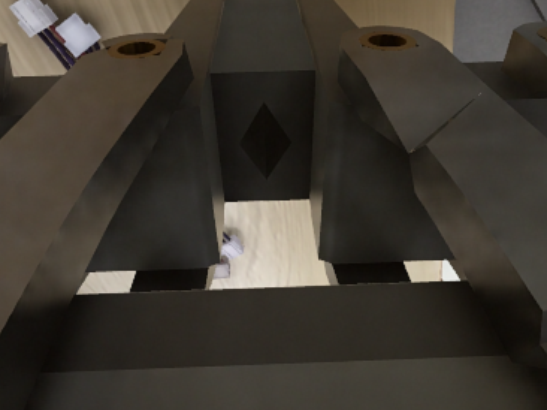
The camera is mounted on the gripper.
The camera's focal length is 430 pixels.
**Question:** After a 4.4 cm push forward along its pointing axis, is the end effector still shy of the wire assembly at x=44, y=20?
**Answer:** no

**Question:** can u tell if the wire assembly at x=44, y=20 is left or right of gripper
**Answer:** left

**Question:** Along the tool's pointing axis, how far past the tip is point x=120, y=18?
**Answer:** 3.7 cm

**Question:** how far is point x=138, y=27 in front of gripper along the direction its pointing
**Answer:** 3.7 cm

**Question:** Given the gripper's current pointing direction, how far ahead of the fingertips is point x=144, y=14?
**Answer:** 3.7 cm

**Question:** Do I correct left or right to get aligned with point x=138, y=27?
**Answer:** left

**Question:** Is point x=144, y=14 leftward or rightward of the gripper?
**Answer:** left

